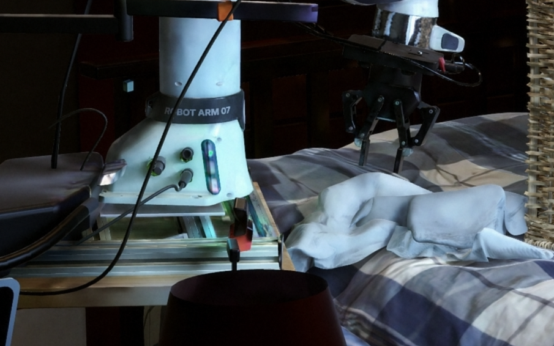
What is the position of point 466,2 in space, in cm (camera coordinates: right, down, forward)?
(31.0, -27.8, 517.1)

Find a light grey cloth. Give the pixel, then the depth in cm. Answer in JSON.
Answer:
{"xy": [329, 236], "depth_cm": 444.2}

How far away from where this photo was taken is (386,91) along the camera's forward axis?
4.473 m

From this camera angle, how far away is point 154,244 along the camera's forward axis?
13.557ft

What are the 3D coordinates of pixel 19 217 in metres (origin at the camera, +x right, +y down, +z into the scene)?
(-0.333, 0.058, 4.100)

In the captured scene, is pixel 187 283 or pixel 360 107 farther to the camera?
pixel 360 107

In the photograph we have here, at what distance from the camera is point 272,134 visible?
5.040m

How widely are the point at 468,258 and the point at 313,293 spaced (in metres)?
1.665

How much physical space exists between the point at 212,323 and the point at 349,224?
75.88 inches

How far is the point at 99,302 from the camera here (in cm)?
407.0

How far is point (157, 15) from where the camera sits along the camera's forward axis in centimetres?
366.0

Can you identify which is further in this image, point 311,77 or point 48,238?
point 311,77

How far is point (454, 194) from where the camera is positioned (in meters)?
4.473

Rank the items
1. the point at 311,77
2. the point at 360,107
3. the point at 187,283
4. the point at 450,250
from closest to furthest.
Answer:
the point at 187,283, the point at 450,250, the point at 311,77, the point at 360,107

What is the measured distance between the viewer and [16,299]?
3.074 m

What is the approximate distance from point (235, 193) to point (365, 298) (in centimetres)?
23.1

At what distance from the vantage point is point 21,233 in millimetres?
4107

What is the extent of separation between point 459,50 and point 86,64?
0.655 metres
